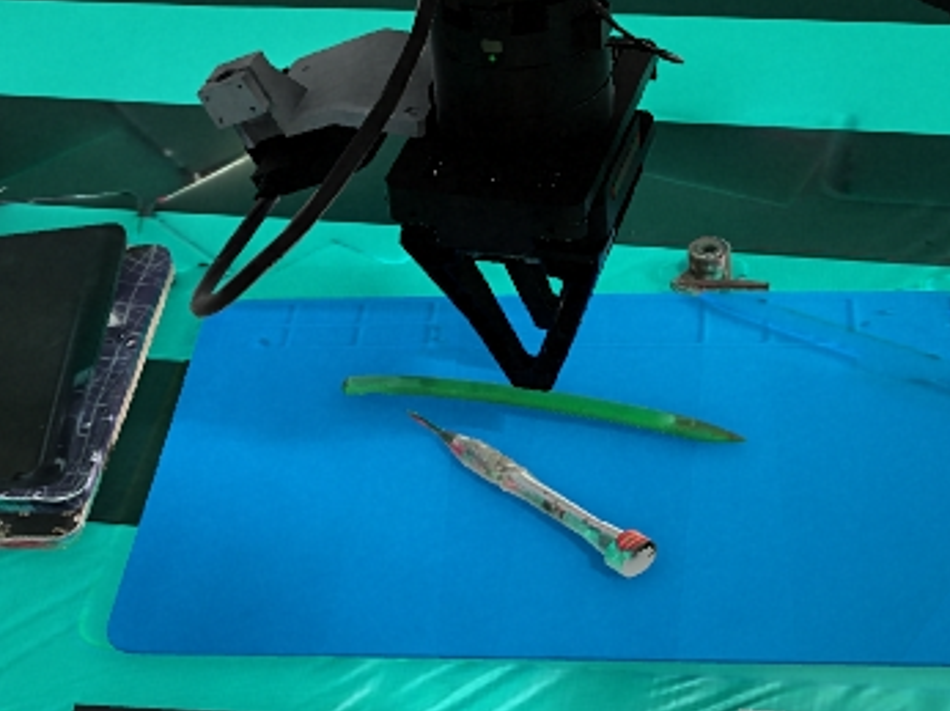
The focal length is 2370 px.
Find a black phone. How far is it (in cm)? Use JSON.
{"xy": [28, 360], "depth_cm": 88.2}
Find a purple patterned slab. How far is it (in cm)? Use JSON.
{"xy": [138, 278], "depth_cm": 92.8}
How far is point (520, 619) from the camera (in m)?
0.759
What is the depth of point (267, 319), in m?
0.911
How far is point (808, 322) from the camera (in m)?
0.862
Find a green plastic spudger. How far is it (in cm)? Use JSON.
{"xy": [523, 396], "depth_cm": 83.8}
